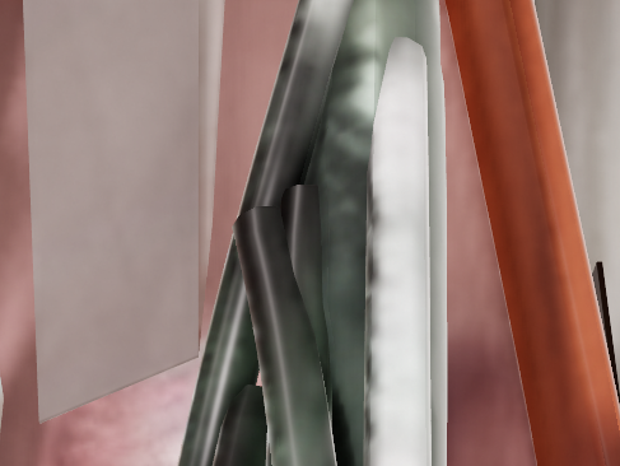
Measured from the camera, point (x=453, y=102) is 26.1 inches away.
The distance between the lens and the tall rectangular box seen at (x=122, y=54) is 20.7 inches.
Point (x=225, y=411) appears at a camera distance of 19.5 inches.
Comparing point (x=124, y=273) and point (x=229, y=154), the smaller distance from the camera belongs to point (x=124, y=273).
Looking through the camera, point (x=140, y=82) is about 20.9 inches away.
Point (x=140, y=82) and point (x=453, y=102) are 6.1 inches apart.
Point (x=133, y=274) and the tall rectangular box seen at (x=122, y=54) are 2.4 inches apart.
